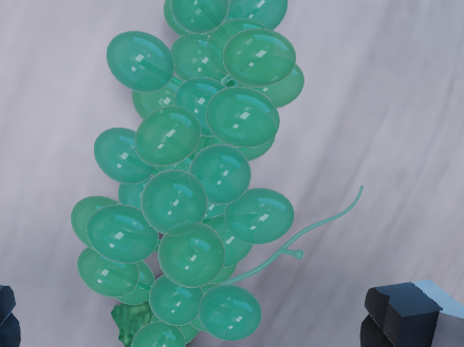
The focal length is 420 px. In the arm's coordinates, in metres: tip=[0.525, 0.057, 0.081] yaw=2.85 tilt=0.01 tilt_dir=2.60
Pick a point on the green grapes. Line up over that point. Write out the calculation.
Green grapes: at (236, 46)
Where the gripper would land: (189, 248)
Gap right in the picture ~ 0.013 m
Gap up in the picture ~ 0.061 m
Picture right, in the arm's axes = (cos(yaw), sin(yaw)) = (cos(2.85), sin(2.85)) = (-0.958, 0.287)
Picture up, in the arm's axes = (-sin(yaw), cos(yaw)) = (-0.287, -0.958)
Move = gap right * picture right + gap up * picture up = 0.013 * (-0.958, 0.287) + 0.061 * (-0.287, -0.958) = (-0.030, -0.055) m
Target = tip + move = (0.525, 0.057) + (-0.030, -0.055) = (0.495, 0.002) m
Distance to move = sqrt((-0.030)**2 + (-0.055)**2) = 0.063 m
Lined up already (within 0.02 m)? 0.063 >= 0.02, so no
